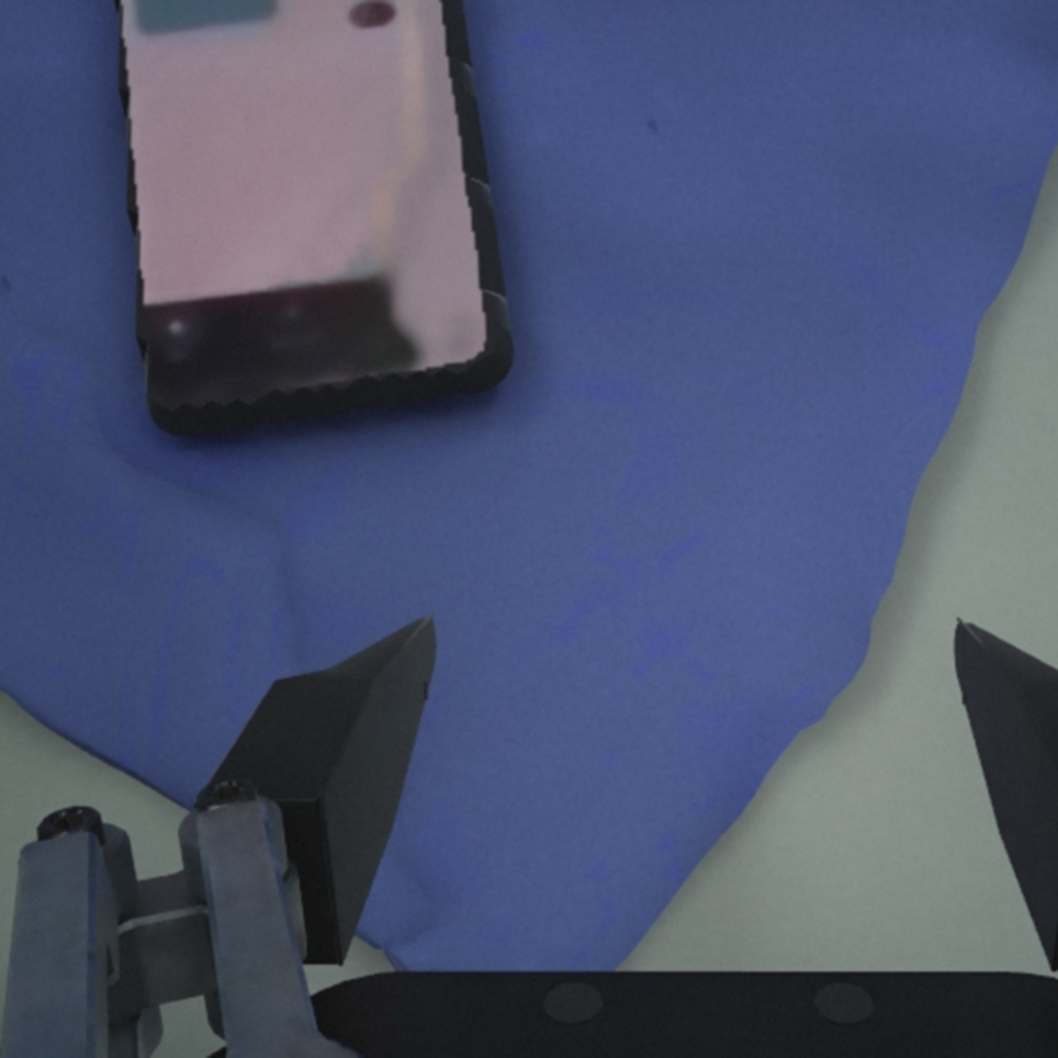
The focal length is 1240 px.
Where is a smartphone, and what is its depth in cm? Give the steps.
Position in the image: (349, 157)
Opposite edges: (130, 221), (486, 169)
Span in the image = √((486 − 130)² + (221 − 169)²) = 360 px
Physical span ≈ 7.4 cm
Distance from the camera = focal length × physical span / span in the image = 1240 × 7.4 / 360 = 25.5 cm
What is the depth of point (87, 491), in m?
0.258
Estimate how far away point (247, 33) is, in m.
0.266
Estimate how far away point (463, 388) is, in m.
0.252
